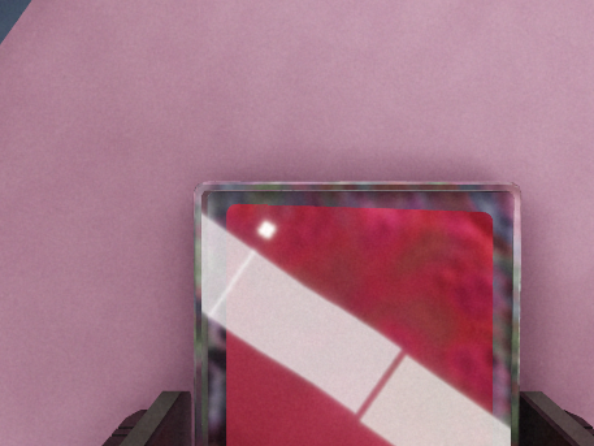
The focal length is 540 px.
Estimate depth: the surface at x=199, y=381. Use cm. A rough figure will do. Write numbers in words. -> thirteen centimetres
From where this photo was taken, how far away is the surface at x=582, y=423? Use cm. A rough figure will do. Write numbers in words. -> thirteen centimetres
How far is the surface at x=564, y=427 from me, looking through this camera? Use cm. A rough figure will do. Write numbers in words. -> twelve centimetres
